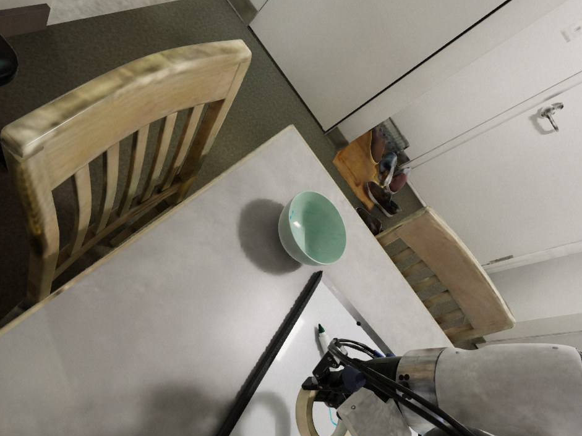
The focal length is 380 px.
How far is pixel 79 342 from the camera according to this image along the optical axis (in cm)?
46.7

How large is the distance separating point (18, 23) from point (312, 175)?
46.21 inches

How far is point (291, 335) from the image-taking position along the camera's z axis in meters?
0.658

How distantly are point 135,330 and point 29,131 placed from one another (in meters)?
0.280

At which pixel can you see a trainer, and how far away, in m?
(376, 191), 2.330 m

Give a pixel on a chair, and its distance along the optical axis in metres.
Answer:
[158, 92], 0.545 metres

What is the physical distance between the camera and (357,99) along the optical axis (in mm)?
2075

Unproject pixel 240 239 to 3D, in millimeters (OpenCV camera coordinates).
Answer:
(-91, 39, 681)

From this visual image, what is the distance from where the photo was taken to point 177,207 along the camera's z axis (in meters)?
0.621

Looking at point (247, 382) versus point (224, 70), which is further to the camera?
point (224, 70)

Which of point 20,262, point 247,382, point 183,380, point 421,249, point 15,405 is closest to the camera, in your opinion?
point 15,405

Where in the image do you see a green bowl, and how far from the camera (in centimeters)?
[324, 227], 78.7 centimeters

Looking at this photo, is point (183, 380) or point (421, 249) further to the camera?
point (421, 249)

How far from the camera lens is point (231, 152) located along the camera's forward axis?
176.5cm

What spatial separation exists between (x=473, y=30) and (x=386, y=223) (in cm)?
115.0

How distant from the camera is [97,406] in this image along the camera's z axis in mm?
455

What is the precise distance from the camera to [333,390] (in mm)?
487

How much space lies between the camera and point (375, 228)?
2160 millimetres

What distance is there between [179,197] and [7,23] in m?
0.916

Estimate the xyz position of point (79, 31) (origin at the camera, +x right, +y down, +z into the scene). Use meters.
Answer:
(-0.823, -0.725, 1.479)
